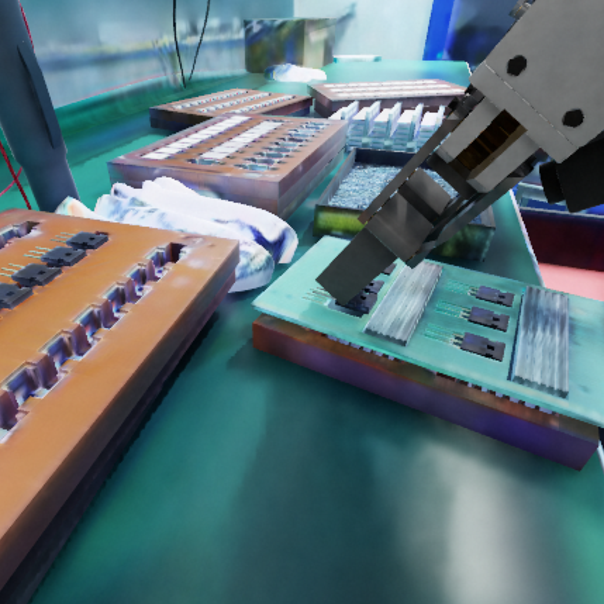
Which is further into the scene, the brown pad tray seen at 252,176 or the green board seen at 601,370?
The brown pad tray.
Which is the far one, the surface at 524,321 or the surface at 546,75?
The surface at 524,321.
From where this photo was taken, how far away is the heat sink seen at 535,321, in mm?
~253 millimetres.
Distance from camera: which is greater, the surface at 375,344 or the surface at 196,244?
The surface at 196,244.
What's the as-the-crow-flies distance from the green board seen at 601,370 to the surface at 120,304, in mm?
~256 millimetres.
Tell me how far into the scene the surface at 204,302 sits, measured from the camera. In mm, please.
~240 millimetres.
How far back from the lens is the surface at 310,321, in mm?
~245 millimetres.
